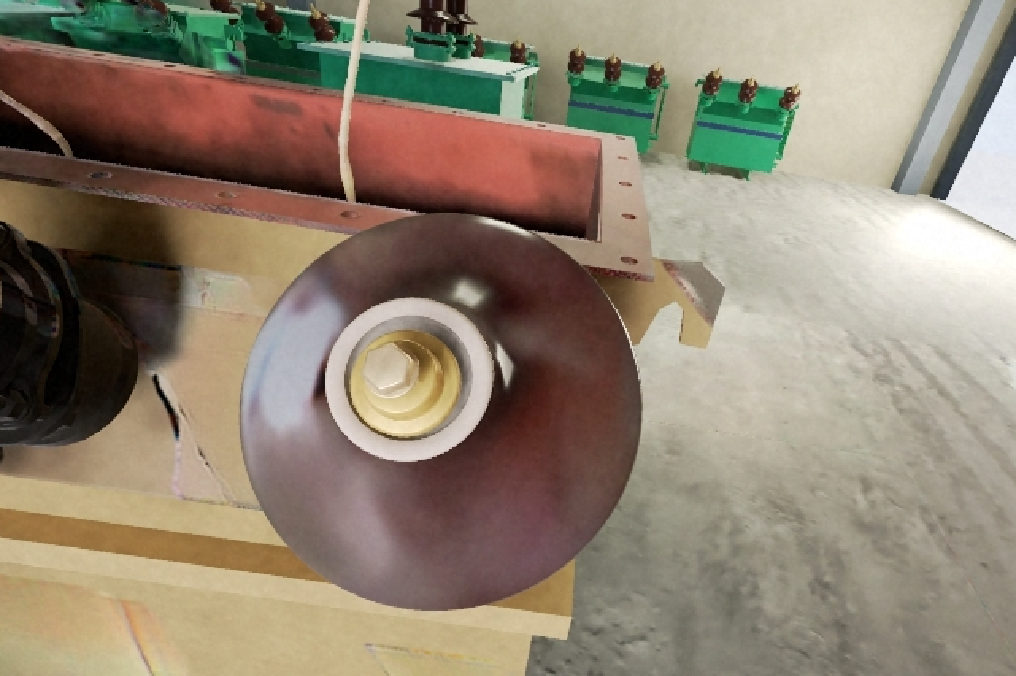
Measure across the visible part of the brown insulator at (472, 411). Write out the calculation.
True size ≈ 12.8 cm
Endpoints: (240, 411), (642, 411)
Size in pixels = 642 - 240 = 402 px
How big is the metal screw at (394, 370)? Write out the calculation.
True size ≈ 1.2 cm
Endpoints: (361, 370), (418, 370)
Size in pixels = 418 - 361 = 57 px
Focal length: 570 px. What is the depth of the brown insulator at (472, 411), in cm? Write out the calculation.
Distance = focal length × true size / size in pixels = 570 × 12.8 / 402 = 18.1 cm
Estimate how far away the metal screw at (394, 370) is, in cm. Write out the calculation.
Distance = focal length × true size / size in pixels = 570 × 1.2 / 57 = 12.0 cm
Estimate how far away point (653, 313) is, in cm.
44.2
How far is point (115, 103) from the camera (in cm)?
65.4
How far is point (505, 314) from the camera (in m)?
0.169
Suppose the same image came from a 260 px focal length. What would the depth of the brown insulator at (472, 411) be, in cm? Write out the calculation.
Distance = focal length × true size / size in pixels = 260 × 12.8 / 402 = 8.3 cm
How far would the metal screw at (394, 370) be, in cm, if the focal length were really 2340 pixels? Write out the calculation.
Distance = focal length × true size / size in pixels = 2340 × 1.2 / 57 = 49.3 cm
